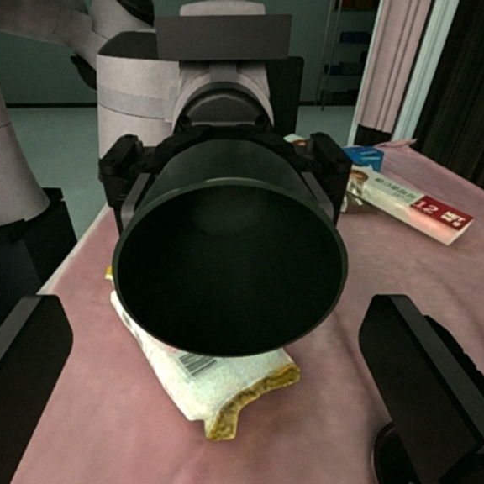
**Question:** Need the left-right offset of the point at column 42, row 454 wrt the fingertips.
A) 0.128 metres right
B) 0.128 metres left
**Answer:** B

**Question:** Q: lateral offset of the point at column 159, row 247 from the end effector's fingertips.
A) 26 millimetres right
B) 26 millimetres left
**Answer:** B

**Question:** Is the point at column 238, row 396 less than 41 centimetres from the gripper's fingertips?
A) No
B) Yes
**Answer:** B

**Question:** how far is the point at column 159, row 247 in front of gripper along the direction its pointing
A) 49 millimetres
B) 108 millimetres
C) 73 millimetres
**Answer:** A

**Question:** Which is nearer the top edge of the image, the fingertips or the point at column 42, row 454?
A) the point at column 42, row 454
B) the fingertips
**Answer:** B

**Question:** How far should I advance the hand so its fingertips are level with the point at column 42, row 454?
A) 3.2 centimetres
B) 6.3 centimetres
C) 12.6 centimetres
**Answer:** A

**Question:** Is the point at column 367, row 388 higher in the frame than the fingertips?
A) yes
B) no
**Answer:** B

